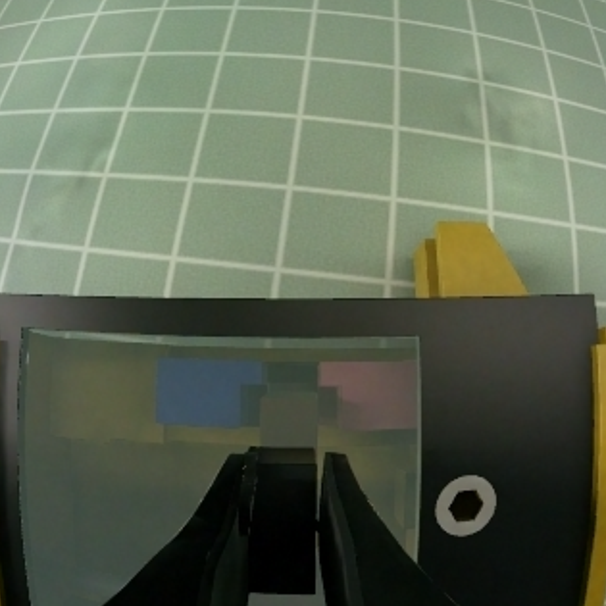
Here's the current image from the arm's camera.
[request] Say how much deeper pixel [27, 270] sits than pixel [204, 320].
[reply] 0.081 m
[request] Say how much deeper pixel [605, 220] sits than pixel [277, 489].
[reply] 0.112 m
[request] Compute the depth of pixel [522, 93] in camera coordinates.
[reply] 0.211 m
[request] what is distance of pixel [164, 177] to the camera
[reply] 0.202 m
